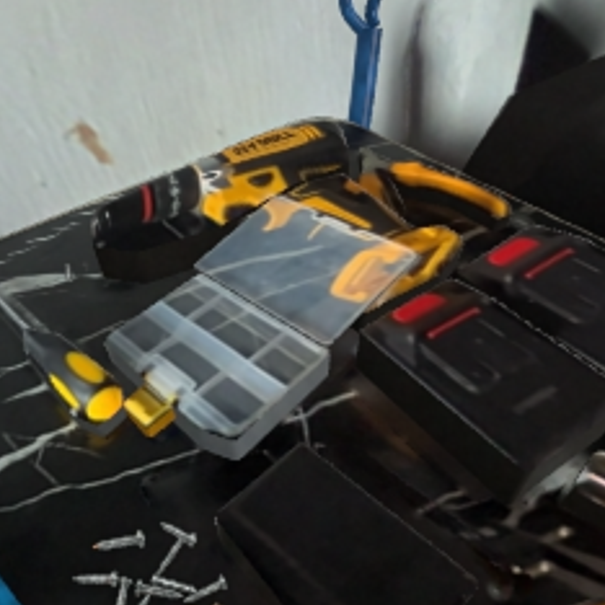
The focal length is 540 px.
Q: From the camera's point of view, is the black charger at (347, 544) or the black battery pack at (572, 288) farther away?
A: The black battery pack.
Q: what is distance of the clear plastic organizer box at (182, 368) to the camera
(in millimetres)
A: 257 mm.
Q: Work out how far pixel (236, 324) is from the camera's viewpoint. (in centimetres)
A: 27.9 cm.
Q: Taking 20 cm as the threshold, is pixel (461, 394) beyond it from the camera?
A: Yes.
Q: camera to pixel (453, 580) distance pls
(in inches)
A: 7.5 in.
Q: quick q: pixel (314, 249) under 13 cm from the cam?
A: No.
